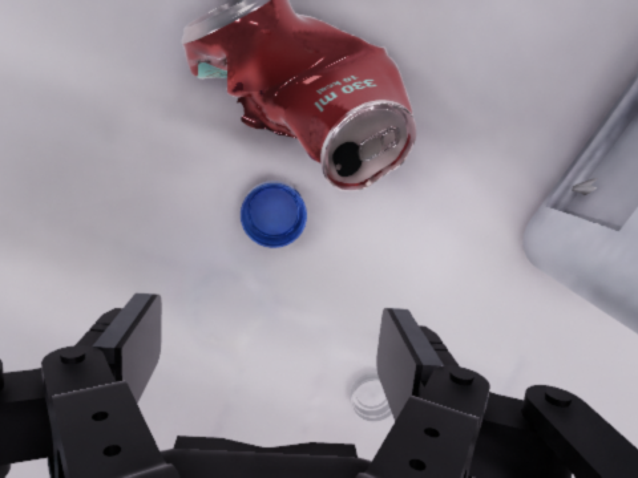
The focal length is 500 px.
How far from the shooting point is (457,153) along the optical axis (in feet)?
1.01

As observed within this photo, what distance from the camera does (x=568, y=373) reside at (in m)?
0.35

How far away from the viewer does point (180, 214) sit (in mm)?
305

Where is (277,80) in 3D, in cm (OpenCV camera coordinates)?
(-2.2, -8.4, 26.2)

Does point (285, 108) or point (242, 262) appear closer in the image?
point (285, 108)

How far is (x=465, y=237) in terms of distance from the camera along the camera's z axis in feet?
1.06

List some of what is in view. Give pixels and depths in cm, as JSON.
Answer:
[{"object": "blue bottle cap", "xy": [269, 222], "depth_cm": 30.8}, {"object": "red crushed can", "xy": [335, 125], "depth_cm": 24.1}]

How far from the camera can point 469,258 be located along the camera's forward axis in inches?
12.85

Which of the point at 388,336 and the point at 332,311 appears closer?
the point at 388,336

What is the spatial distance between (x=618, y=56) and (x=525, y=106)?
5.9 centimetres

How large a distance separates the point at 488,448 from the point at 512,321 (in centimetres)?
25.3

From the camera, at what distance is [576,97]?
0.30 metres

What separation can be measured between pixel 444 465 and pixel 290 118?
0.21 meters

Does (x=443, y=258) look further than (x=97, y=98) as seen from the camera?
Yes

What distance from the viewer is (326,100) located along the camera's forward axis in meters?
0.25

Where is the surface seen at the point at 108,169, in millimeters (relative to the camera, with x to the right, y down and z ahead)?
(-126, -42, 294)

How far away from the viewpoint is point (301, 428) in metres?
0.35

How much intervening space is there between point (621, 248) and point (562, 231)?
0.05 m
